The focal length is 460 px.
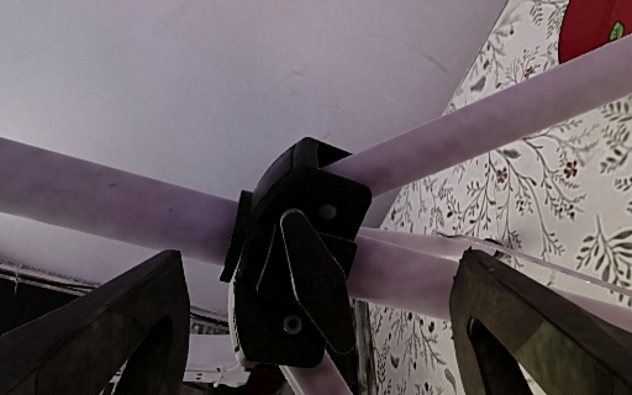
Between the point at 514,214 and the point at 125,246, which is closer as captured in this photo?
the point at 514,214

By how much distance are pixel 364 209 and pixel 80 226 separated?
0.073 m

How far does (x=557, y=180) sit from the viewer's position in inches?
14.38

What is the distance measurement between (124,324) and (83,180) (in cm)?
6.0

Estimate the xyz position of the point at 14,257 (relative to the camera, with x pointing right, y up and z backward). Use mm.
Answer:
(-588, -117, -892)

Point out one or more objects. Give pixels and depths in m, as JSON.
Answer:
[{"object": "music stand", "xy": [278, 232], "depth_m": 0.111}]

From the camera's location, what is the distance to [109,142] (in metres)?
0.726

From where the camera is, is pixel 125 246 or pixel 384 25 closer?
pixel 384 25

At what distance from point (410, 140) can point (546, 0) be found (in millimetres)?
438

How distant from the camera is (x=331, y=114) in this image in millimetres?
685

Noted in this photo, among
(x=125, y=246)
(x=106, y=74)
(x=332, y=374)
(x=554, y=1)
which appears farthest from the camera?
(x=125, y=246)

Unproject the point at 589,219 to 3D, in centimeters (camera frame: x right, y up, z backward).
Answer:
(19.3, -1.5, -32.2)

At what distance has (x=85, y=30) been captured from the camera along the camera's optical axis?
2.033ft

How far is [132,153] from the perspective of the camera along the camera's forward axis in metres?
0.737

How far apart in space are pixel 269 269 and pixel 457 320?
45mm

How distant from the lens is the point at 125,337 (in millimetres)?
69

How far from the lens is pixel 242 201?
0.122m

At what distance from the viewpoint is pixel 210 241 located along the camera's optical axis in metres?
0.120
